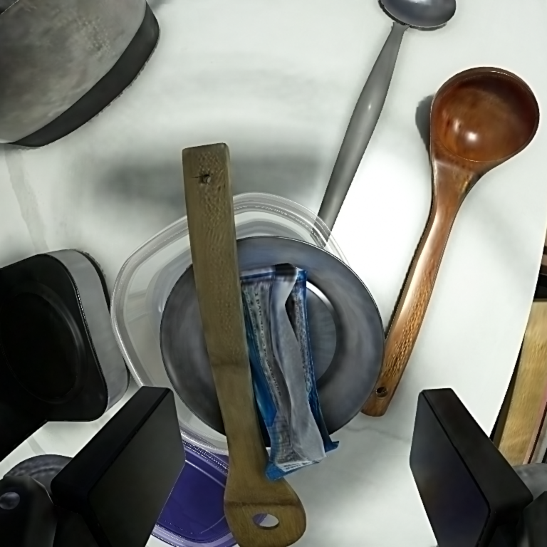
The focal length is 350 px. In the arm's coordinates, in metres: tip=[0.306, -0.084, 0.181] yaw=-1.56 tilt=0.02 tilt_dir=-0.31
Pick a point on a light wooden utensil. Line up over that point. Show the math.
Light wooden utensil: pixel (209, 204)
Where the gripper would land: (304, 299)
Error right in the picture ≈ -0.048 m
Error up in the picture ≈ 0.055 m
Picture right, in the arm's axes = (cos(yaw), sin(yaw)) = (cos(-1.56), sin(-1.56)) = (0.011, -1.000)
Picture up, in the arm's axes = (-sin(yaw), cos(yaw)) = (1.000, 0.011)
Move = error right × picture right + error up × picture up = -0.048 × (0.011, -1.000) + 0.055 × (1.000, 0.011) = (0.054, 0.049) m
New position = tip + move = (0.306, -0.084) + (0.054, 0.049) = (0.360, -0.035) m
Distance to move = √(0.054² + 0.049²) = 0.073 m
Lined up before the move (within 0.02 m)? 0.073 ≥ 0.02, so no
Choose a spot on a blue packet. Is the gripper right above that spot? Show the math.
Blue packet: pixel (282, 394)
Where the gripper would land: (304, 299)
Error right in the picture ≈ -0.013 m
Error up in the picture ≈ -0.052 m
Picture right, in the arm's axes = (cos(yaw), sin(yaw)) = (cos(-1.56), sin(-1.56)) = (0.011, -1.000)
Picture up, in the arm's axes = (-sin(yaw), cos(yaw)) = (1.000, 0.011)
Move = error right × picture right + error up × picture up = -0.013 × (0.011, -1.000) + (-0.052) × (1.000, 0.011) = (-0.052, 0.012) m
New position = tip + move = (0.306, -0.084) + (-0.052, 0.012) = (0.254, -0.072) m
Distance to move = √((-0.052)² + 0.012²) = 0.053 m
Lined up (within 0.02 m)? 0.053 ≥ 0.02, so no
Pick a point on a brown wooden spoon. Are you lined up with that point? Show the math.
Brown wooden spoon: pixel (476, 102)
Where the gripper would land: (304, 299)
Error right in the picture ≈ 0.123 m
Error up in the picture ≈ 0.135 m
Picture right, in the arm's axes = (cos(yaw), sin(yaw)) = (cos(-1.56), sin(-1.56)) = (0.011, -1.000)
Picture up, in the arm's axes = (-sin(yaw), cos(yaw)) = (1.000, 0.011)
Move = error right × picture right + error up × picture up = 0.123 × (0.011, -1.000) + 0.135 × (1.000, 0.011) = (0.136, -0.122) m
New position = tip + move = (0.306, -0.084) + (0.136, -0.122) = (0.442, -0.206) m
Distance to move = √(0.136² + (-0.122)²) = 0.183 m
Lined up (within 0.02 m)? 0.183 ≥ 0.02, so no
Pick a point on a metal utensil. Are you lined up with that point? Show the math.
Metal utensil: pixel (342, 165)
Where the gripper would land: (304, 299)
Error right in the picture ≈ 0.027 m
Error up in the picture ≈ 0.086 m
Picture right, in the arm's axes = (cos(yaw), sin(yaw)) = (cos(-1.56), sin(-1.56)) = (0.011, -1.000)
Picture up, in the arm's axes = (-sin(yaw), cos(yaw)) = (1.000, 0.011)
Move = error right × picture right + error up × picture up = 0.027 × (0.011, -1.000) + 0.086 × (1.000, 0.011) = (0.086, -0.026) m
New position = tip + move = (0.306, -0.084) + (0.086, -0.026) = (0.392, -0.110) m
Distance to move = √(0.086² + (-0.026)²) = 0.090 m
Lined up (within 0.02 m)? 0.090 ≥ 0.02, so no
